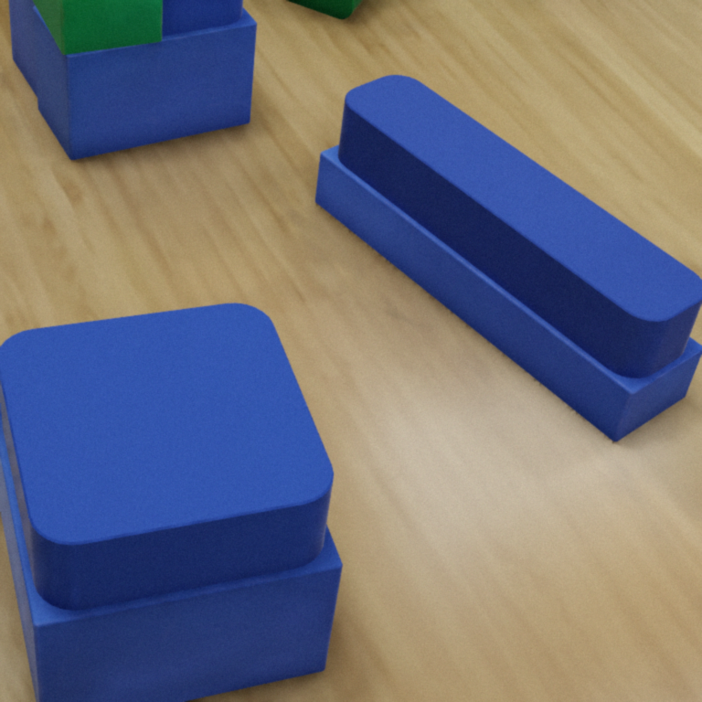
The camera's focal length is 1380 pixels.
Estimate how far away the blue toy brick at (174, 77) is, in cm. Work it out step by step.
Actual span: about 6.9 cm
Opposite edges: (36, 83), (253, 74)
Span in the image = sqrt((253 - 36)^2 + (83 - 74)^2) = 217 px
Depth = focal length * actual span / span in the image = 1380 * 6.9 / 217 = 43.9 cm
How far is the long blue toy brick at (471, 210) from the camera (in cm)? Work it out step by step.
Actual span: about 12.7 cm
Opposite edges: (343, 107), (689, 385)
Span in the image = sqrt((689 - 343)^2 + (385 - 107)^2) = 444 px
Depth = focal length * actual span / span in the image = 1380 * 12.7 / 444 = 39.5 cm
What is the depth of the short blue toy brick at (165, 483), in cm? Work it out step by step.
Actual span: about 8.3 cm
Opposite edges: (143, 314), (194, 699)
Span in the image = sqrt((194 - 143)^2 + (699 - 314)^2) = 388 px
Depth = focal length * actual span / span in the image = 1380 * 8.3 / 388 = 29.5 cm
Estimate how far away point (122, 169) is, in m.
0.436
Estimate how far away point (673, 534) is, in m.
0.350
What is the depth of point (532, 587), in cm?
33.3
